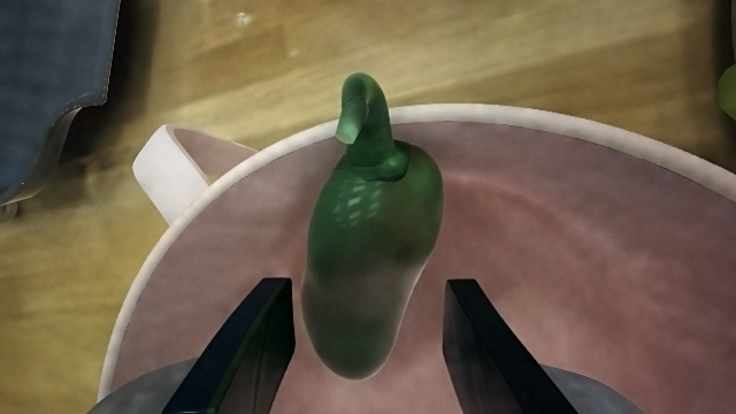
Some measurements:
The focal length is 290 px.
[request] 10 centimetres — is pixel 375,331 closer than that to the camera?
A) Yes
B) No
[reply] A
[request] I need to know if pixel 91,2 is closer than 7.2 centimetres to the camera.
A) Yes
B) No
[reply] B
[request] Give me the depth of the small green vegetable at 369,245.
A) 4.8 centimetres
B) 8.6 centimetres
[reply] A
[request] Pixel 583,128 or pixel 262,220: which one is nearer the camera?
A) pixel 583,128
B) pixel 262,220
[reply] A
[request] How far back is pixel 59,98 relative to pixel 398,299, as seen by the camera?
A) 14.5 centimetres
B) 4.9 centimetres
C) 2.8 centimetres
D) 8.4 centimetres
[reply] D
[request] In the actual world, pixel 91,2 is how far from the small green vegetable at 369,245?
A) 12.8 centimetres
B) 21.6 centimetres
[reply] B
